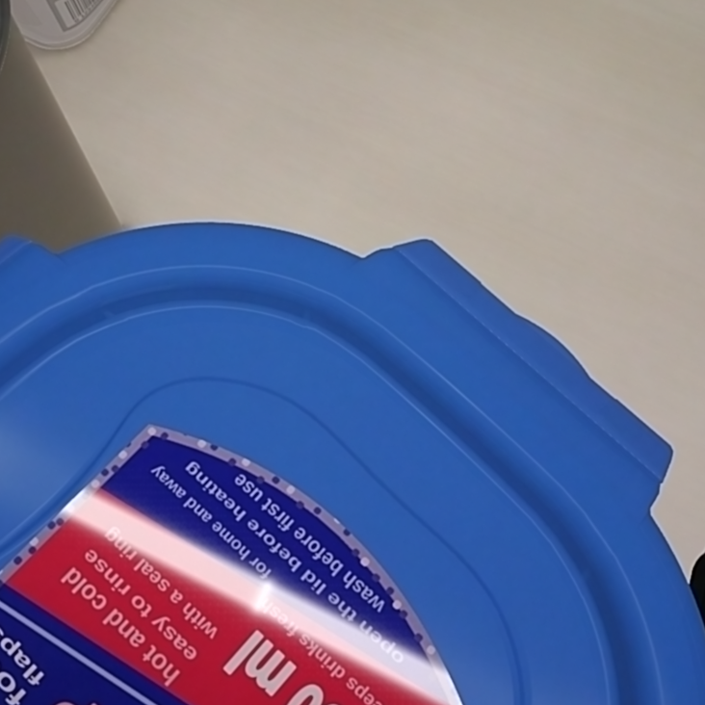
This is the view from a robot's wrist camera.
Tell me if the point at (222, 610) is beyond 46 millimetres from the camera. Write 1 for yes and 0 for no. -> 1
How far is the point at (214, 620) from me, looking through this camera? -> approx. 6.8 centimetres
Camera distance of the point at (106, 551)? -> approx. 6.9 centimetres
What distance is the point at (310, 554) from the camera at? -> approx. 7.0 centimetres
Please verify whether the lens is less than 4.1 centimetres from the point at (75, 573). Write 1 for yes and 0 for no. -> 0
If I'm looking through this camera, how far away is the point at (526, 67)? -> approx. 35.3 centimetres
